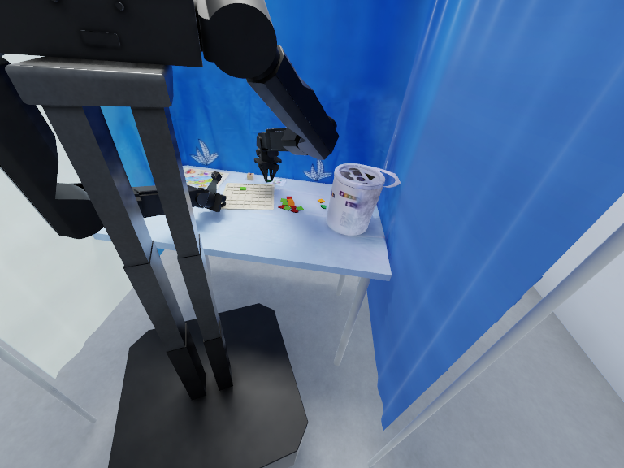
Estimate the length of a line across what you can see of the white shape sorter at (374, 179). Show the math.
Real span ~ 22.6 cm
Edge pixels: (334, 171), (399, 184)
Apparent span = sqrt((399 - 334)**2 + (184 - 171)**2) = 66 px
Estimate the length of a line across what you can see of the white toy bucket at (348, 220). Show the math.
Real span ~ 16.3 cm
Edge pixels: (329, 203), (372, 212)
Apparent span = sqrt((372 - 329)**2 + (212 - 203)**2) = 44 px
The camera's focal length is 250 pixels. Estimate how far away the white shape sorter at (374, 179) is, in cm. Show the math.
Depth = focal length * real span / apparent span = 250 * 22.6 / 66 = 85.6 cm
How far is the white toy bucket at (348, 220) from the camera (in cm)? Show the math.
Depth = focal length * real span / apparent span = 250 * 16.3 / 44 = 92.6 cm
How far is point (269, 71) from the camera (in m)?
0.49
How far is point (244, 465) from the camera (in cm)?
77.3
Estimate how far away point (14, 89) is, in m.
0.39
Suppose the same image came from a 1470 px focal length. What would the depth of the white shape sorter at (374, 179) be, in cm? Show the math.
Depth = focal length * real span / apparent span = 1470 * 22.6 / 66 = 503.4 cm
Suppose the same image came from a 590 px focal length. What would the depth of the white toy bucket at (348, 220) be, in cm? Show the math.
Depth = focal length * real span / apparent span = 590 * 16.3 / 44 = 218.6 cm
